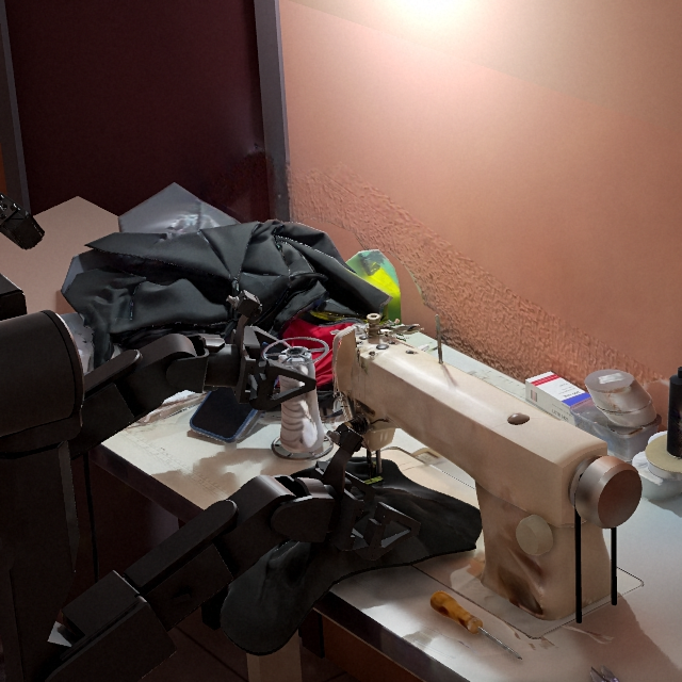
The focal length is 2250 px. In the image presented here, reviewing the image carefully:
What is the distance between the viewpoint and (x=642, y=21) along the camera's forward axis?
280.0 centimetres

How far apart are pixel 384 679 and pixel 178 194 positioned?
2.939 ft

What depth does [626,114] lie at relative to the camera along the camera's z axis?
2877 mm

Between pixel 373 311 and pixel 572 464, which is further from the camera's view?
pixel 373 311

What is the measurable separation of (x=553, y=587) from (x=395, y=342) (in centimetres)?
40.5

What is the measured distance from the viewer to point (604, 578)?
2.676m

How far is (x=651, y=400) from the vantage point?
2966 millimetres

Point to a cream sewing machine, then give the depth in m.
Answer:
(508, 475), 2.636 m

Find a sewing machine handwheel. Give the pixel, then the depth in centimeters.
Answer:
[603, 493], 253.3 centimeters

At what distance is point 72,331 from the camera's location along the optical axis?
3228 millimetres

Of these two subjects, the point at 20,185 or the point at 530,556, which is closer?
the point at 530,556

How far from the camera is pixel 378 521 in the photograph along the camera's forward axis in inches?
103.95

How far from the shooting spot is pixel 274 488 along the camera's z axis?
2615 mm

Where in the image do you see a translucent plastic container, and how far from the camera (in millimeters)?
(612,399), 2924 millimeters

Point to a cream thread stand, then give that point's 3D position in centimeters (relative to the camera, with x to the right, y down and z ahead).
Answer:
[658, 445], at (39.7, 13.2, 282.5)

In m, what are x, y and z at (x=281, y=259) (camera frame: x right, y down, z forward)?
(-0.084, -0.115, 3.191)

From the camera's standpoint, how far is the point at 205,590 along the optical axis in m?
2.590

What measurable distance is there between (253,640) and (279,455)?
40.2 cm

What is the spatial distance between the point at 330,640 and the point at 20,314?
5.092ft

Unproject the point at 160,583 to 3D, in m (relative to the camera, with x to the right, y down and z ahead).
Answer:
(-0.205, 0.275, 2.554)

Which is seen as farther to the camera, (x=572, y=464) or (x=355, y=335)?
(x=355, y=335)
